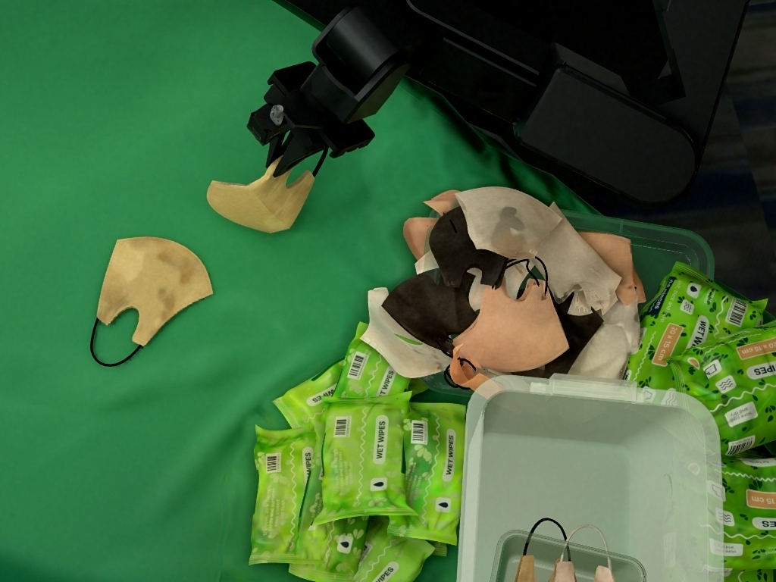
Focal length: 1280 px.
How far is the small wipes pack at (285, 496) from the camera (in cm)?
135.7
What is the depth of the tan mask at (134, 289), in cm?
136.8
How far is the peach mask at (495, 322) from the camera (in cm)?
137.2
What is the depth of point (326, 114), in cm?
121.5
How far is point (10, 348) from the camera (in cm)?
134.9
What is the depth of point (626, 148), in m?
1.200
